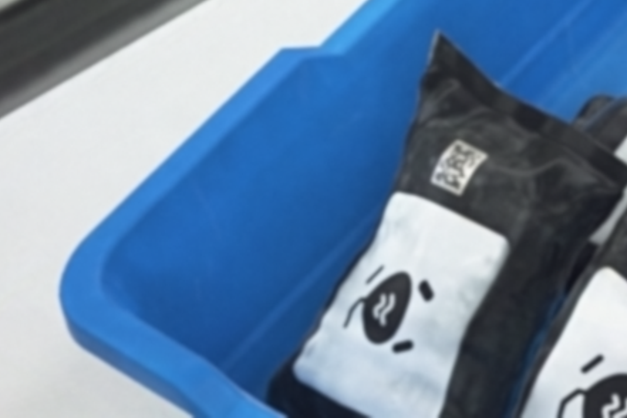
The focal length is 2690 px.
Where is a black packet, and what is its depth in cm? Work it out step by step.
Pixel: (448, 320)
Endpoints: (373, 228), (551, 314)
Size in pixels = √((551 − 373)² + (314 − 228)²) = 198 px
Actual size ≈ 6.0 cm
Distance = focal length × actual size / size in pixels = 2690 × 6.0 / 198 = 81.5 cm
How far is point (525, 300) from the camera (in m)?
0.763
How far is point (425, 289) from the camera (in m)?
0.769
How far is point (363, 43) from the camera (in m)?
0.838
